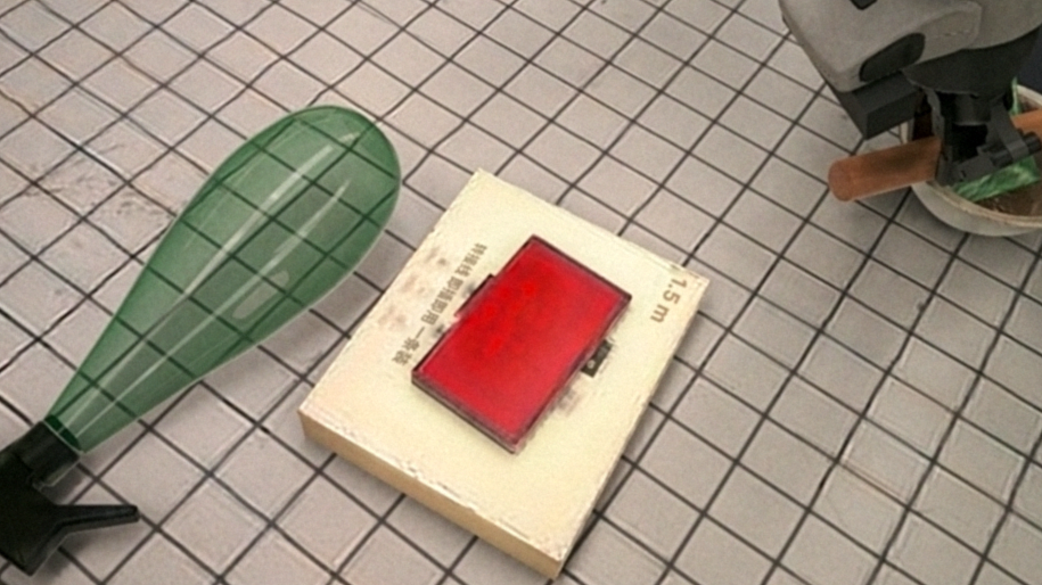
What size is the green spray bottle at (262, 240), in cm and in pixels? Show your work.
Actual size ≈ 24.4 cm
Endpoints: (63, 440), (377, 126)
Apparent size = √((377 - 63)² + (440 - 126)²) = 444 px
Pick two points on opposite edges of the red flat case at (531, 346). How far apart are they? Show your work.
Actual size ≈ 7.8 cm
Endpoints: (468, 297), (572, 378)
Apparent size = √((572 - 468)² + (378 - 297)²) = 132 px
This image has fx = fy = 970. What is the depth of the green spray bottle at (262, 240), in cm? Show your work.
Depth = focal length · actual size / apparent size = 970 · 24.4 / 444 = 53.3 cm
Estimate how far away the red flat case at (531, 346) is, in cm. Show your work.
Depth = focal length · actual size / apparent size = 970 · 7.8 / 132 = 57.3 cm
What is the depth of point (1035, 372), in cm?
62.1
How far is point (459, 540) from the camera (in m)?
0.539
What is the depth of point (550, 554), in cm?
50.1
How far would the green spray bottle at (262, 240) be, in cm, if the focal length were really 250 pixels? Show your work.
Depth = focal length · actual size / apparent size = 250 · 24.4 / 444 = 13.7 cm
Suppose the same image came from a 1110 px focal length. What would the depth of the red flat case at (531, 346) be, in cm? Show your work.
Depth = focal length · actual size / apparent size = 1110 · 7.8 / 132 = 65.6 cm
